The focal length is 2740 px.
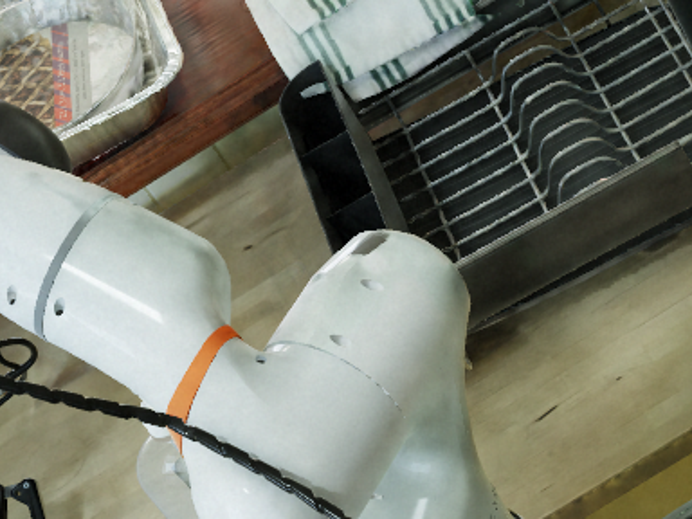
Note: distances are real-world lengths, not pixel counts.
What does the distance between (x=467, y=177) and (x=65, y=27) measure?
0.459 metres

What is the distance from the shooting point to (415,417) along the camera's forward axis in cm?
179.7

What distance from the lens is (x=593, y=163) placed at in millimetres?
2330

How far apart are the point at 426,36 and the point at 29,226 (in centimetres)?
76.3

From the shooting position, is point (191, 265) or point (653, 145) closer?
point (191, 265)

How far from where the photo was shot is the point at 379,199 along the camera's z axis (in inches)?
91.33

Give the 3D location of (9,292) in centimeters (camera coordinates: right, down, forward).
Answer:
(-22.4, 2.2, 182.2)

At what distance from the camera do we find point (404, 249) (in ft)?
5.954

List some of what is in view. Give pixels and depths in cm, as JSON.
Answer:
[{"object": "plate rack", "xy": [633, 209], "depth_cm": 226.1}, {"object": "cutlery holder", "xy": [343, 209], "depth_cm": 234.1}]

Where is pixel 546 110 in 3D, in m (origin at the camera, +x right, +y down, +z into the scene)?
(0.176, -0.130, 2.403)

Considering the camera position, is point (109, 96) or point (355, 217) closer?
point (355, 217)

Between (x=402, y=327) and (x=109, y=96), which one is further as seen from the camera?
(x=109, y=96)

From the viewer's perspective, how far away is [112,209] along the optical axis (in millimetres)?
1820

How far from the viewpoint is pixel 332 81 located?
2486 mm

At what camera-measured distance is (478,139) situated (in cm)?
249.7

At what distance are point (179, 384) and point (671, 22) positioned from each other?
2.616ft

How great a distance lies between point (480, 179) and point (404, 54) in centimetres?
13.9

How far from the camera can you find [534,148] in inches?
96.64
